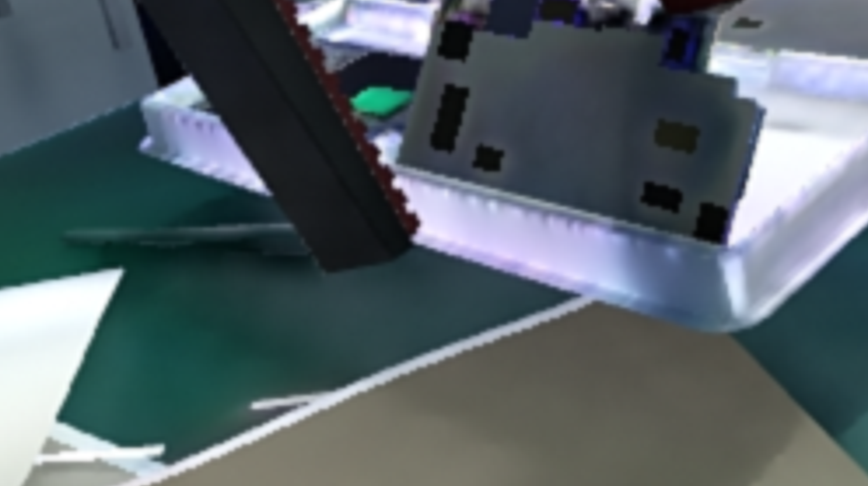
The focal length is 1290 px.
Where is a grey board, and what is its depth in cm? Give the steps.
Position in the image: (491, 78)
Endpoints: (564, 206), (613, 3)
Apparent size = sqrt((613 - 564)**2 + (206 - 3)**2) = 209 px
Physical size ~ 4.4 cm
Depth = focal length * physical size / apparent size = 1290 * 4.4 / 209 = 27.2 cm
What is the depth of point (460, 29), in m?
0.303
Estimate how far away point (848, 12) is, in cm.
33.6
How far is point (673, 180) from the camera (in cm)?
25.3
